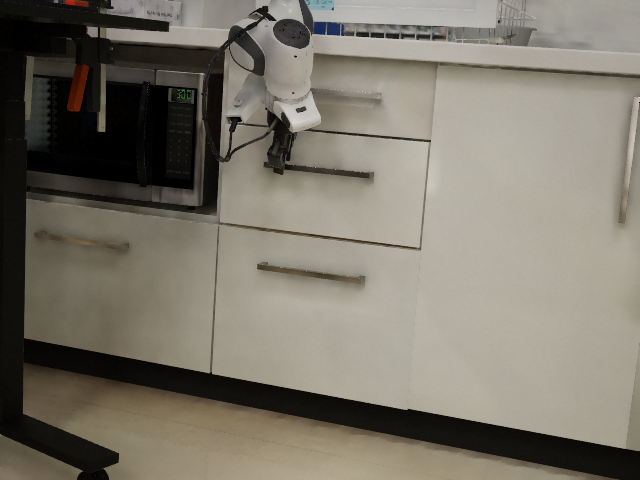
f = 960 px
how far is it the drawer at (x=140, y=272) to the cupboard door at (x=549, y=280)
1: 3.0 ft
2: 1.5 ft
1

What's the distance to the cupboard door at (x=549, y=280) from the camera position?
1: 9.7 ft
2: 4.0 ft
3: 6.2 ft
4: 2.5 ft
3

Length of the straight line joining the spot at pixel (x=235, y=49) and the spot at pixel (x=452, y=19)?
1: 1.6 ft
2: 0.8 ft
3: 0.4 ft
1

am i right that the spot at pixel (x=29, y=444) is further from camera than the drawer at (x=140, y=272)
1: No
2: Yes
1

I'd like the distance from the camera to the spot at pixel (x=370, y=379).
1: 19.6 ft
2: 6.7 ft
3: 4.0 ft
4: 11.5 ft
2

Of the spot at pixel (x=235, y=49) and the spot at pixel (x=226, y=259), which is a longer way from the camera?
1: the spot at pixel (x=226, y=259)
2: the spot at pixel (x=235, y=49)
1

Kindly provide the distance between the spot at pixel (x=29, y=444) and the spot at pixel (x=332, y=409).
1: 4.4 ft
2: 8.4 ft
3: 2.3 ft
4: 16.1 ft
3

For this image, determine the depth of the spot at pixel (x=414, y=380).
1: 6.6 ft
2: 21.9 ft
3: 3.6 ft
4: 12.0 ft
1

